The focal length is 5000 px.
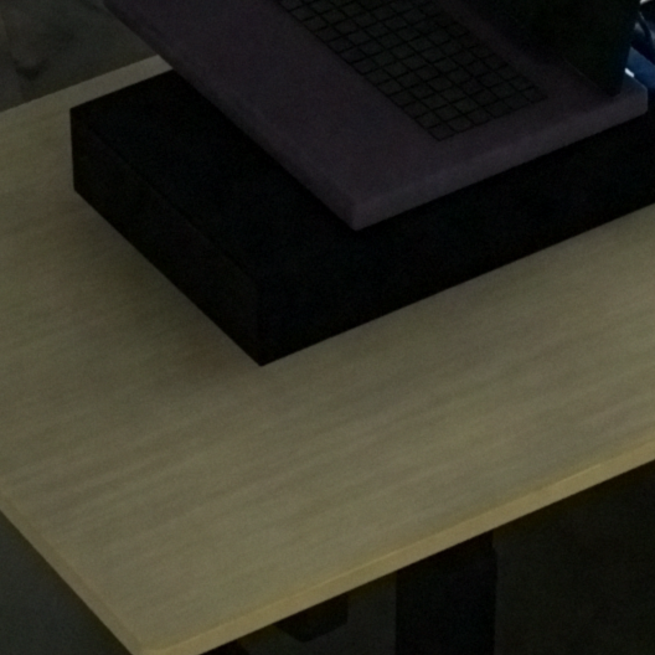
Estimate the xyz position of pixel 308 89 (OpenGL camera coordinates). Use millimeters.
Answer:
(-16, 200, -4202)

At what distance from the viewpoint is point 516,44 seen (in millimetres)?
4252

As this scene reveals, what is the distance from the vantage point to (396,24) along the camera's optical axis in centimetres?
427.2

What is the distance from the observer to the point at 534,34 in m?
4.253

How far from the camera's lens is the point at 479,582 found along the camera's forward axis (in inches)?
166.96

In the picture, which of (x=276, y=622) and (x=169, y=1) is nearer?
(x=276, y=622)

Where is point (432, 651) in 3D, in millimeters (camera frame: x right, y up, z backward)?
(90, -277, -4283)

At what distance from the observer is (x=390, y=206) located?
4.094 m

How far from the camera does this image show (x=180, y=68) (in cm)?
425.8

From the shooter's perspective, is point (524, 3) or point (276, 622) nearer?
point (276, 622)

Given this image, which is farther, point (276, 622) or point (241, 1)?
point (241, 1)

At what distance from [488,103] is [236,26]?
0.244 meters

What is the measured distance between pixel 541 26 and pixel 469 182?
186 millimetres

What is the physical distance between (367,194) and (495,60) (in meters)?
0.215

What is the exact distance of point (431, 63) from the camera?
13.872 ft

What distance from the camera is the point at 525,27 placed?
4.262m

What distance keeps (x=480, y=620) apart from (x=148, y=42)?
1.873ft
